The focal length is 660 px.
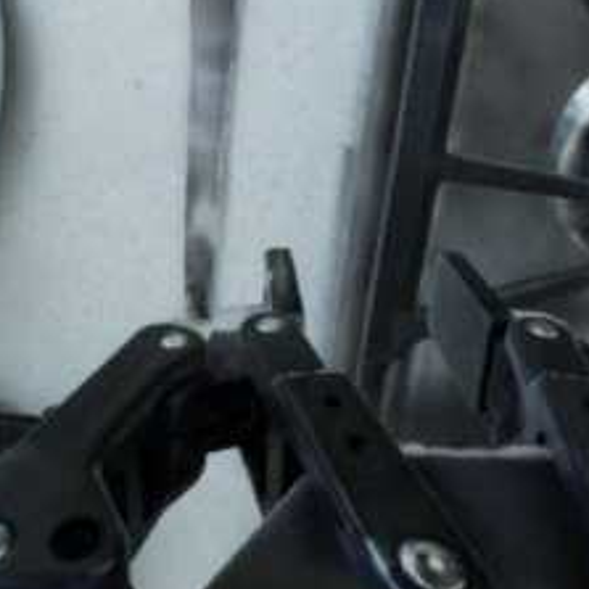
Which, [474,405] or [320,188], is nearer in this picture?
[474,405]

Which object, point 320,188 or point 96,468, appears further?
point 320,188

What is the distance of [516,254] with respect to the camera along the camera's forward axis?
35.0cm

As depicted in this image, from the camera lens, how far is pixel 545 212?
0.34 metres

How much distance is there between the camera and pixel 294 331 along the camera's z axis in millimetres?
124

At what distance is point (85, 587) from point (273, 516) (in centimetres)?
2.4

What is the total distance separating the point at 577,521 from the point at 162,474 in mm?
65

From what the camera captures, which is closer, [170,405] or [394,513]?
[394,513]

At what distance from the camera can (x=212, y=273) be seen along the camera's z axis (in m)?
0.31

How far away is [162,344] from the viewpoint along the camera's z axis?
11.7 cm

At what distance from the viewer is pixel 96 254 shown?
0.984 feet

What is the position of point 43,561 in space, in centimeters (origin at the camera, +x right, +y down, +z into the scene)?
(-2.8, 2.8, 7.7)

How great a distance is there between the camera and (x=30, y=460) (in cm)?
9.0

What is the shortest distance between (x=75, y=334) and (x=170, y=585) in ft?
0.53

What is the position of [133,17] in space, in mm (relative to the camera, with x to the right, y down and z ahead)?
(-67, -115, 250)

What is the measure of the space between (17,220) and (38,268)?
0.082ft

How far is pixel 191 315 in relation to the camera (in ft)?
1.04
